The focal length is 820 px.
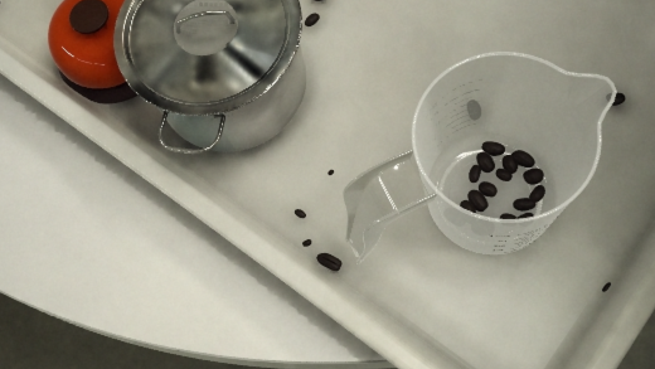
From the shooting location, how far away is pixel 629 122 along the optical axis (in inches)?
17.87

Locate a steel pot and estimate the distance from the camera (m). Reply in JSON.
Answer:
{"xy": [226, 130], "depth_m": 0.438}

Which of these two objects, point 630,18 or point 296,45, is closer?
point 296,45

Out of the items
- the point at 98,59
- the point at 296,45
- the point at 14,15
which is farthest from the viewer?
the point at 14,15

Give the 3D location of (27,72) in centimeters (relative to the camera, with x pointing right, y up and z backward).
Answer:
(-17.6, 6.6, -47.4)

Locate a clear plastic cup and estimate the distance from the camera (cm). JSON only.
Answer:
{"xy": [495, 96], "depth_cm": 41.6}

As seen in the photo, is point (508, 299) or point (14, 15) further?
point (14, 15)

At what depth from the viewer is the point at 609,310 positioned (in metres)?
0.408

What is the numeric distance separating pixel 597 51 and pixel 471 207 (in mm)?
121

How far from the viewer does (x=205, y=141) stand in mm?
455

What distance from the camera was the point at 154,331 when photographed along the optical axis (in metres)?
0.447

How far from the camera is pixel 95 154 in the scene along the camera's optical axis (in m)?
0.487

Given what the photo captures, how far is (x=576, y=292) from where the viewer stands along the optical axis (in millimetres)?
426

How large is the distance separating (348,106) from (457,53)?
2.81 inches

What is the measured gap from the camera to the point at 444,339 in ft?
1.394

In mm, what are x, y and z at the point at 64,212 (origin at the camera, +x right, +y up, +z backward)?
(-155, -16, -476)

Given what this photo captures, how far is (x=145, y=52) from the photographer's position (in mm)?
423

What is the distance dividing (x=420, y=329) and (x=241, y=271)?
103 millimetres

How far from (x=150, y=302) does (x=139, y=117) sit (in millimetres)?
112
